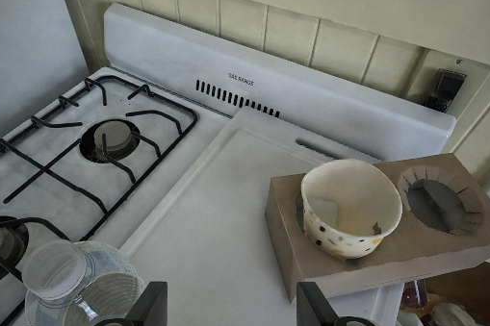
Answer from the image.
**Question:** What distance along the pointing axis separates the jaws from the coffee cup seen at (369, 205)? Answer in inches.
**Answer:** About 8.1in.

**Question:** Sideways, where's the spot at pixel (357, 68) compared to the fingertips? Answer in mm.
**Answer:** 190mm right.

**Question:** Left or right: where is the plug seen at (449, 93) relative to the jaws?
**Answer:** Right.

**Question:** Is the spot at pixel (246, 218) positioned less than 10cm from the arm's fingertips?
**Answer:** Nope.

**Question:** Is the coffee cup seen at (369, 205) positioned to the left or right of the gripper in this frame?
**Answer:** Right.

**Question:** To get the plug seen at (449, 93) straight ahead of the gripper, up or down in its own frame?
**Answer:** Up.

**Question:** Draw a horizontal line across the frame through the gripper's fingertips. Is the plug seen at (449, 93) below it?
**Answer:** Nope.

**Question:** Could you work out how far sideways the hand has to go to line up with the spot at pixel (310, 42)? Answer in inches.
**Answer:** 4.8in right.

